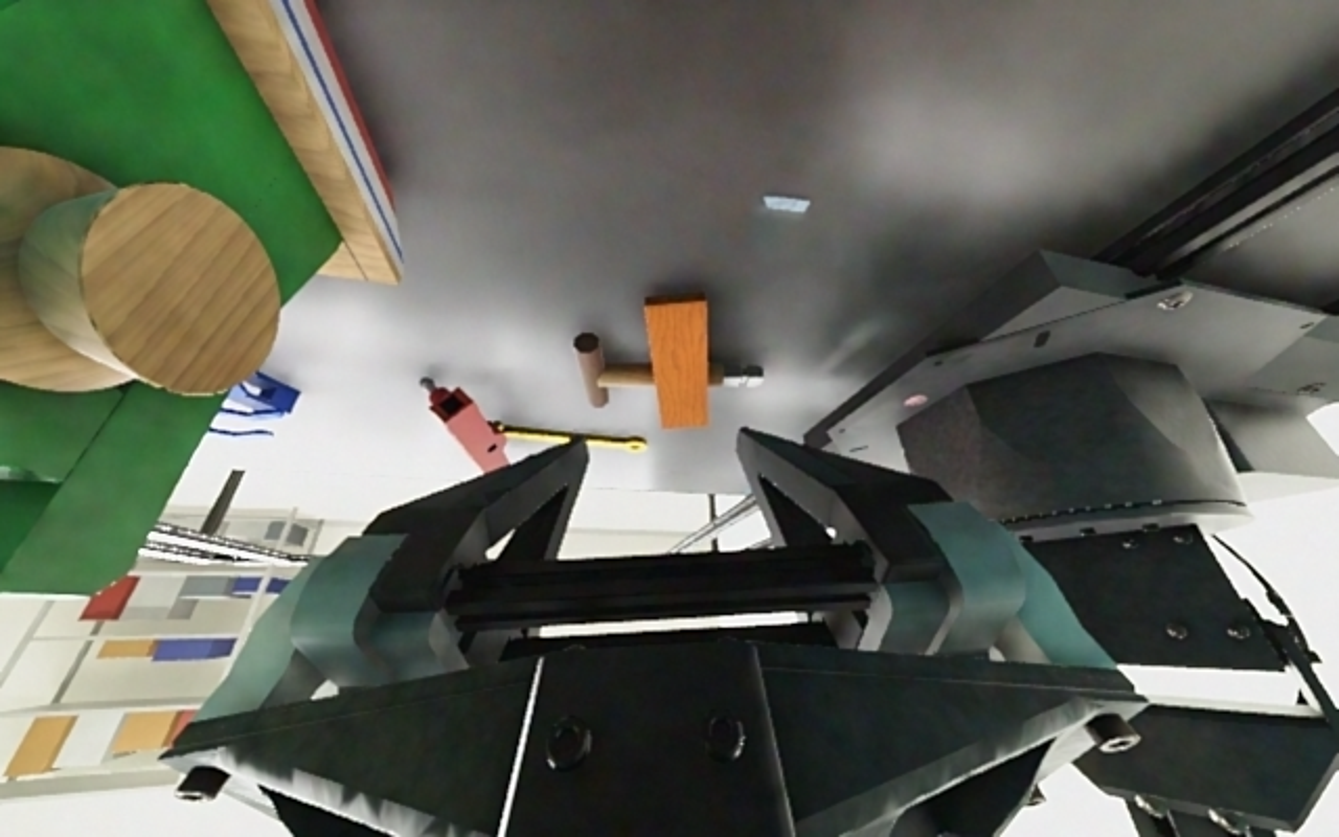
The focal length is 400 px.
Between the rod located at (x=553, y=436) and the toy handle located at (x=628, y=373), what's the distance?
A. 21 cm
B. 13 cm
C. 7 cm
B
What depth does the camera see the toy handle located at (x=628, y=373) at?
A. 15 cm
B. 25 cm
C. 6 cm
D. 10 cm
B
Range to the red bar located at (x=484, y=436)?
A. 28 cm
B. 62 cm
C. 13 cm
A
